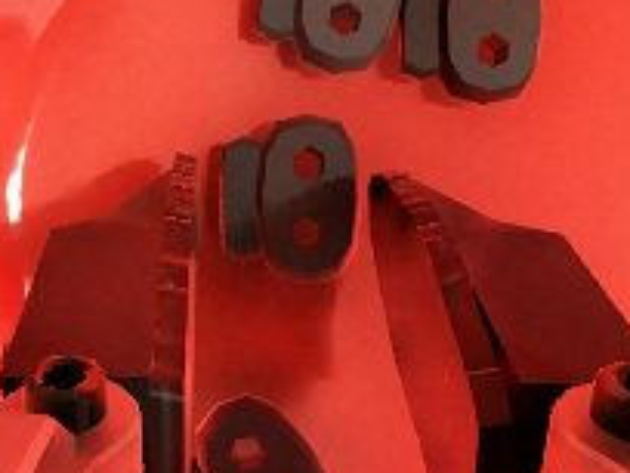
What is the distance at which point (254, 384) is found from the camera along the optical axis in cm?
13.9

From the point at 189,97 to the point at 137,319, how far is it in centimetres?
6.2

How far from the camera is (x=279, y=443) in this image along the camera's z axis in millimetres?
132

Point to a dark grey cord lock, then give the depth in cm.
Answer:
(254, 168), 13.3 cm

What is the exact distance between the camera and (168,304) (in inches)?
3.27

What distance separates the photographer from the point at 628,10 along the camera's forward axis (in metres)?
0.143

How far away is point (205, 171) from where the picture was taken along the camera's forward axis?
138 mm

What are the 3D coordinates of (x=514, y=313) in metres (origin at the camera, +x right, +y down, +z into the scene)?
(0.016, 0.006, 0.086)

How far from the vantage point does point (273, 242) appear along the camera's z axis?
0.131 metres

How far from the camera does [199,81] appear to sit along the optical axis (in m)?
0.138

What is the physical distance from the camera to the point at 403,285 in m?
0.109

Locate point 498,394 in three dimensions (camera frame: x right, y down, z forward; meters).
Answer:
(0.014, 0.012, 0.080)
